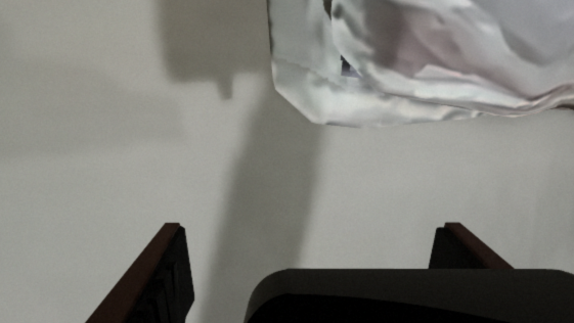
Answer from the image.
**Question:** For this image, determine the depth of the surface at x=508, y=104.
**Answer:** 9.7 inches

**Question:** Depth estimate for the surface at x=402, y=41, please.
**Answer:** 8.2 inches

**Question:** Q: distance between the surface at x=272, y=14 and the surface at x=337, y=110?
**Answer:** 3.3 inches

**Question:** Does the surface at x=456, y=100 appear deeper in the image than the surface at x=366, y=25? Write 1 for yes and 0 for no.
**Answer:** 1

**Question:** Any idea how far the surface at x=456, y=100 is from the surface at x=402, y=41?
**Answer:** 3.0 inches

